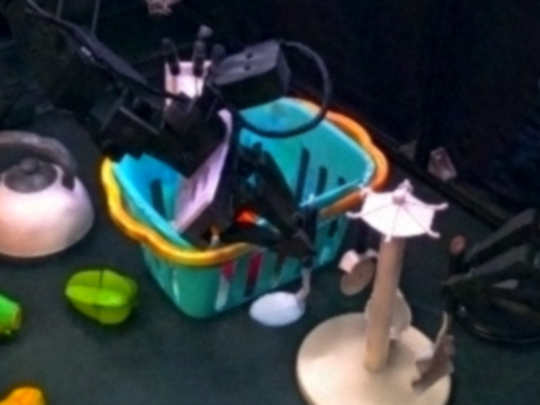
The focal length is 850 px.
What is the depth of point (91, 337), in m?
0.824
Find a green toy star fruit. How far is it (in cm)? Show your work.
Position in the image: (113, 294)
Endpoints: (107, 323), (125, 276)
Apparent size = sqrt((125 - 107)^2 + (323 - 276)^2) = 50 px
True size: about 4.9 cm
Distance from the camera = focal length * true size / apparent size = 850 * 4.9 / 50 = 83.3 cm
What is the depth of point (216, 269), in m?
0.788
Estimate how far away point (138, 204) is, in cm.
79.5
